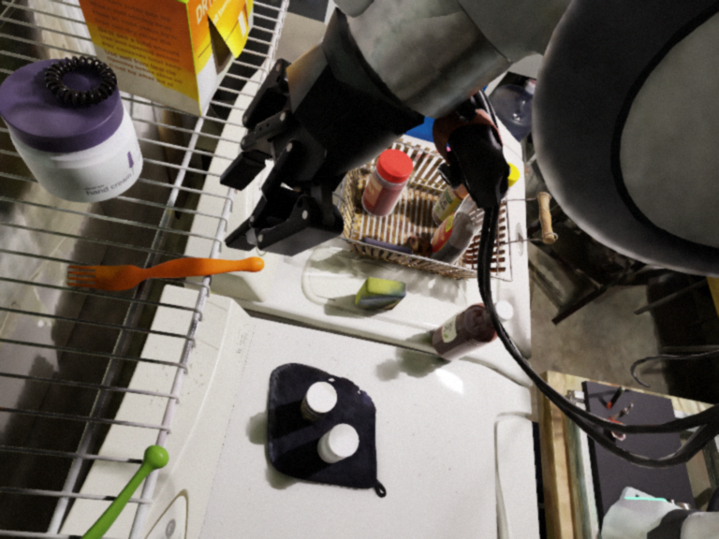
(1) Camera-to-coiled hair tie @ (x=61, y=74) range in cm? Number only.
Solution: 35.3
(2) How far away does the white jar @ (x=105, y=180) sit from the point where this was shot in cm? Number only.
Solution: 38.9
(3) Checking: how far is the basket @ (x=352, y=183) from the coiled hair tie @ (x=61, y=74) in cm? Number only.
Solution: 52.7
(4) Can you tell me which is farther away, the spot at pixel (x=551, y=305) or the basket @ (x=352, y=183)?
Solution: spot at pixel (x=551, y=305)
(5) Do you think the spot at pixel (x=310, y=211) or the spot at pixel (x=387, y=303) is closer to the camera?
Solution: spot at pixel (x=310, y=211)
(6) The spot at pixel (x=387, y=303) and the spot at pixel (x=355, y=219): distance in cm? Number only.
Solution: 19.8
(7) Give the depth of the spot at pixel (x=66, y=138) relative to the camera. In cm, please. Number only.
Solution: 34.0
